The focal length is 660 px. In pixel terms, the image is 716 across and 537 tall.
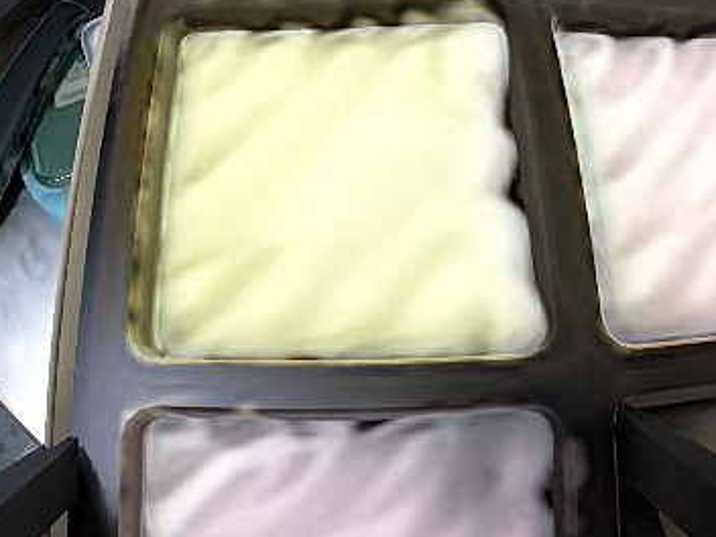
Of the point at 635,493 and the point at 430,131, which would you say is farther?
the point at 430,131

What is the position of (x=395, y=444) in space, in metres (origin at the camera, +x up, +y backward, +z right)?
(-0.029, -0.105, 0.006)

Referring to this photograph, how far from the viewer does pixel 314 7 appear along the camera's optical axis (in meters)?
0.125

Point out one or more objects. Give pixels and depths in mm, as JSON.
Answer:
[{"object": "long black utensil", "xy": [70, 9], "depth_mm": 267}]

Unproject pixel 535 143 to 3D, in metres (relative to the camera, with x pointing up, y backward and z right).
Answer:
(0.022, -0.116, 0.033)

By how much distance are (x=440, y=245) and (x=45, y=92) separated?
22.4 centimetres

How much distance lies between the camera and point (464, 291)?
0.372 feet

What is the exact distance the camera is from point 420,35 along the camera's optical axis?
128 mm

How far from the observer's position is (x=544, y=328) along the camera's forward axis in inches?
4.42

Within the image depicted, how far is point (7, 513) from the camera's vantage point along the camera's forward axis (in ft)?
0.245

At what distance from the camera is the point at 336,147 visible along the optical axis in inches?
4.78

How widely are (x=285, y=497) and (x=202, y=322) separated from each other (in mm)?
32

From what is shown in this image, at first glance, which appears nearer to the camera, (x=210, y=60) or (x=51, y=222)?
(x=210, y=60)

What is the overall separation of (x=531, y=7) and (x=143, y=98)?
7.9 cm

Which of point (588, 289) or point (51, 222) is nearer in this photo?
point (588, 289)

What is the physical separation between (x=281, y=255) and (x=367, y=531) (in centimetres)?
4.9

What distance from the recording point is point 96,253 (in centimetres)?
10.8

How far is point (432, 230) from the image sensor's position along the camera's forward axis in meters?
0.117
